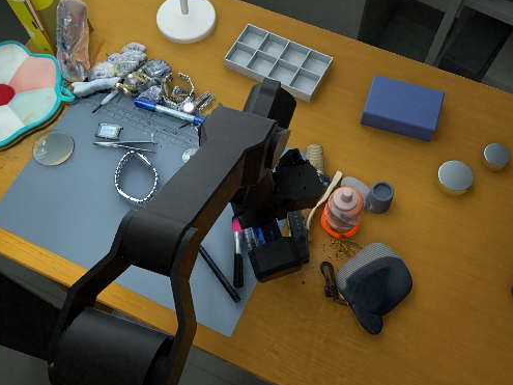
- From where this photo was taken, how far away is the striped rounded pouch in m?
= 0.696
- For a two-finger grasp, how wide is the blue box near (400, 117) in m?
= 0.119
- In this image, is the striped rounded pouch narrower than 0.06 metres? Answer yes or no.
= No
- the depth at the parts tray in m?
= 0.888
